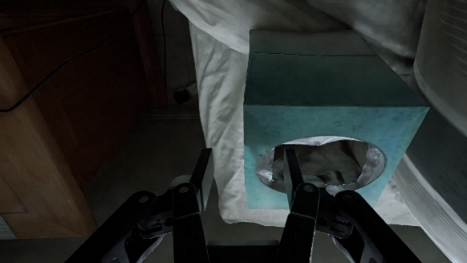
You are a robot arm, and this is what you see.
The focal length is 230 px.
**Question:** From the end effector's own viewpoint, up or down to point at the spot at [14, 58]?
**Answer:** up

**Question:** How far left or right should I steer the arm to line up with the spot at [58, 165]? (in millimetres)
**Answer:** left: 326

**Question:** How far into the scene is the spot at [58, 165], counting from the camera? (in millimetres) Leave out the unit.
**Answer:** 388

